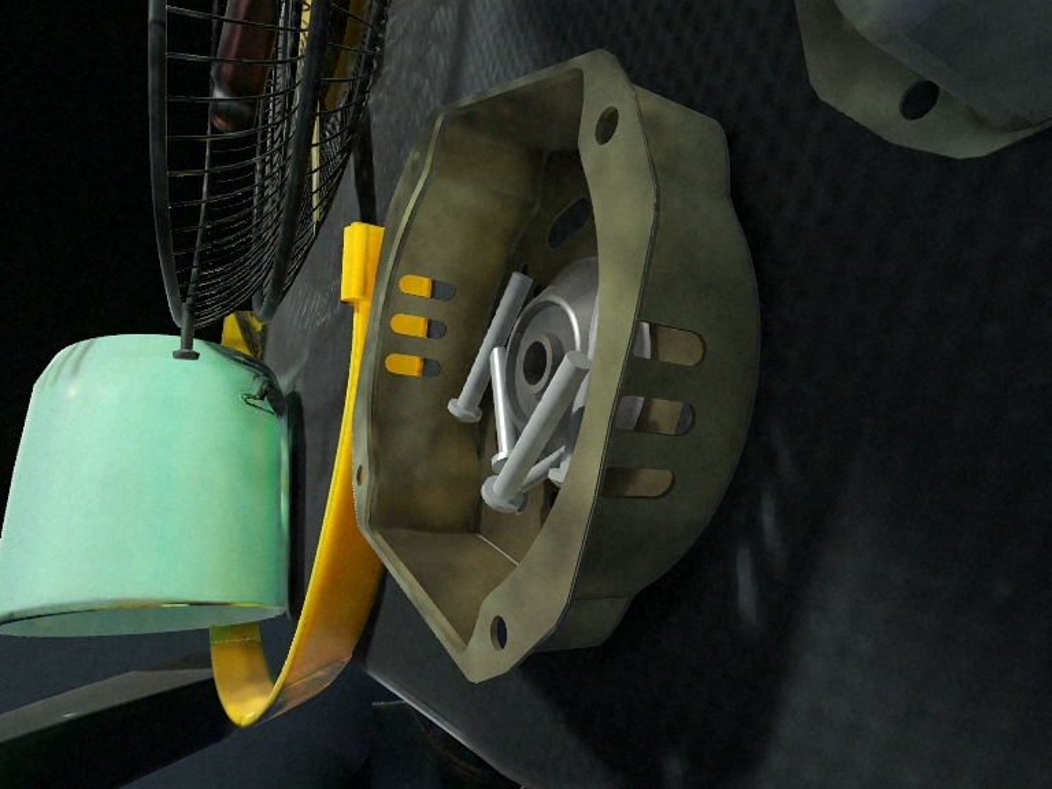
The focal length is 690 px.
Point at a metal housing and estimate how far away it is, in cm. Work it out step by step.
Location: (588, 111)
Endpoints: (506, 673), (614, 54)
Apparent size = sqrt((614 - 506)^2 + (673 - 54)^2) = 628 px
Real size ≈ 8.1 cm
Depth = focal length * real size / apparent size = 690 * 8.1 / 628 = 8.9 cm
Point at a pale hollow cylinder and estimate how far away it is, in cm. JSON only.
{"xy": [156, 460], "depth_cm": 27.3}
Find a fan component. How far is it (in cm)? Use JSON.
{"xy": [159, 141], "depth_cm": 18.3}
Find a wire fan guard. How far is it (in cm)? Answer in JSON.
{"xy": [341, 119], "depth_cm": 30.1}
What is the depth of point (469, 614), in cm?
11.8
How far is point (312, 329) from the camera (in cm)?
32.9
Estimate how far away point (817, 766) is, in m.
0.083
